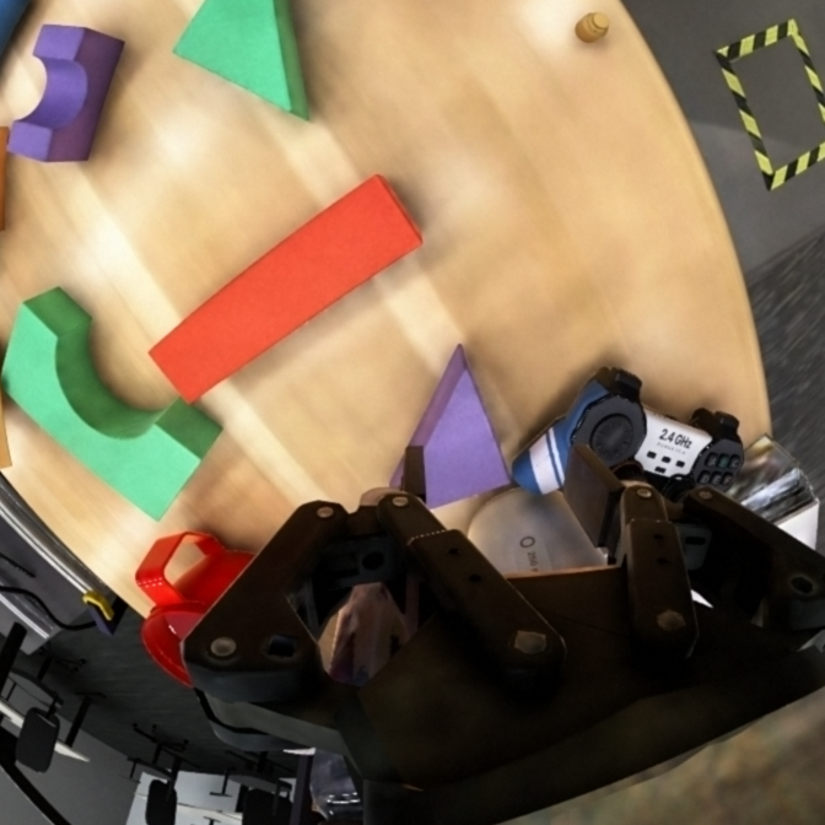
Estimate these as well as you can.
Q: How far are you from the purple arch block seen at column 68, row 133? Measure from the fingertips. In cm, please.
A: Something like 27.1 cm.
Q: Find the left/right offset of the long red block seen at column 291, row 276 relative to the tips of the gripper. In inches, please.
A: 3.3 in left to line up with the long red block seen at column 291, row 276.
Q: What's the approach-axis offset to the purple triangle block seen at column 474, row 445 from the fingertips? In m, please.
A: Roughly 0.067 m ahead of the tips.
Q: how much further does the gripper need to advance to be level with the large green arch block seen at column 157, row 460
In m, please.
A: 0.072 m in the pointing direction.
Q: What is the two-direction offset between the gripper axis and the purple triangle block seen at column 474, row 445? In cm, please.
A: The sideways and vertical offset from the gripper's axis to the purple triangle block seen at column 474, row 445 is 0.2 cm right and 2.0 cm down.
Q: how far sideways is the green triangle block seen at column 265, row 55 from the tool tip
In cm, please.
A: I'd say 9.3 cm left.
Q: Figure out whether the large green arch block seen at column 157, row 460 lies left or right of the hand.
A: From what I can see, left.
